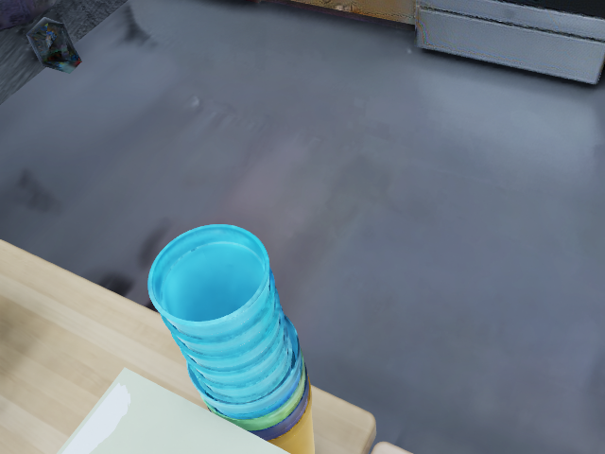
Operator: the spot at pixel (476, 289) or the blue cup at (214, 302) nearer to camera
Robot: The blue cup at (214, 302)
Operator: What's nearer the camera in this picture, the spot at pixel (587, 248) or the spot at pixel (423, 435)?
Robot: The spot at pixel (423, 435)
Operator: Does the spot at pixel (602, 435) appear deeper in the image than the spot at pixel (543, 248)? Write 1 for yes and 0 for no.
Robot: 0
Operator: Which is nearest the camera out of the spot at pixel (447, 230) and the spot at pixel (492, 408)?
Robot: The spot at pixel (492, 408)
Operator: What is the distance between the spot at pixel (492, 408) and the blue cup at (214, 302), measured point to point? A rough figure will do. Write numbers in words.
Robot: Five feet
Operator: If you measured straight from the spot at pixel (587, 248) to the spot at pixel (602, 435) with a ruler, what would you get? A rough figure will do. Write numbers in words.
Robot: Two feet
